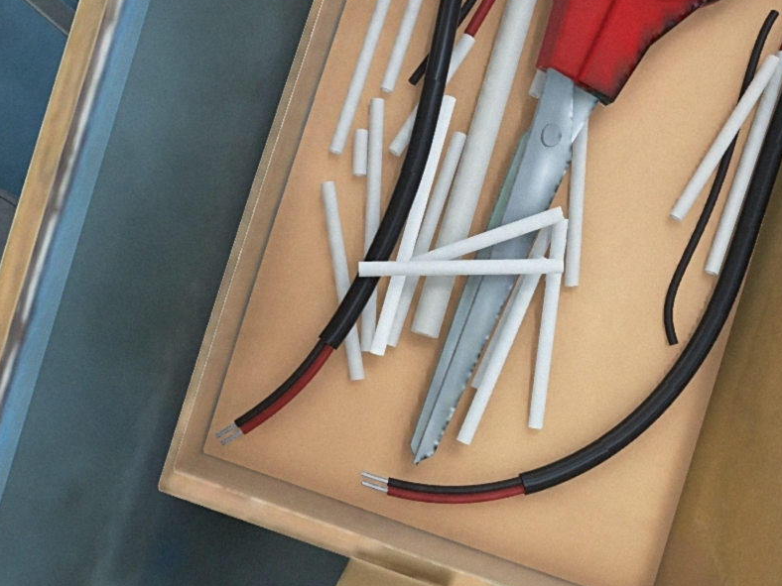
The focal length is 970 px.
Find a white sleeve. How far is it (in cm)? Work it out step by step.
Location: (718, 153)
Edge pixels: (674, 219), (775, 56)
Apparent span = √((775 − 674)² + (219 − 56)²) = 192 px
Physical span ≈ 4.9 cm
Distance from the camera = focal length × physical span / apparent span = 970 × 4.9 / 192 = 24.8 cm
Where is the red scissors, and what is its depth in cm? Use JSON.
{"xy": [593, 14], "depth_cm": 24.1}
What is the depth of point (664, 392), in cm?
24.6
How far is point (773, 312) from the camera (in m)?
0.236
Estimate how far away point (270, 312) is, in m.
0.251
